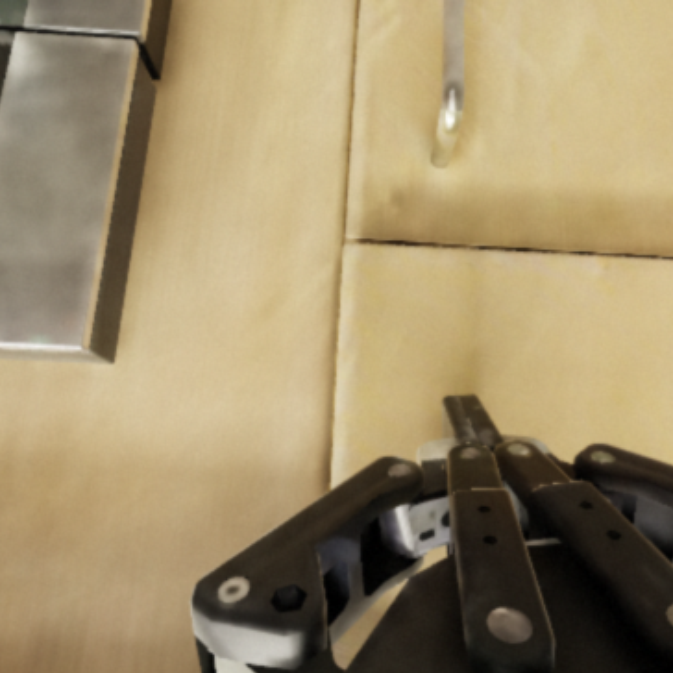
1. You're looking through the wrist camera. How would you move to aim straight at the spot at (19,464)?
6.1 inches to the left; 0.8 inches down.
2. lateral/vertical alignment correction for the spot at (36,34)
6.0 inches to the left; 5.0 inches up.
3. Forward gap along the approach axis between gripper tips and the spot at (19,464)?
About 0.5 inches.
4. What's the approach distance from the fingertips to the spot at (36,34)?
About 3.0 inches.
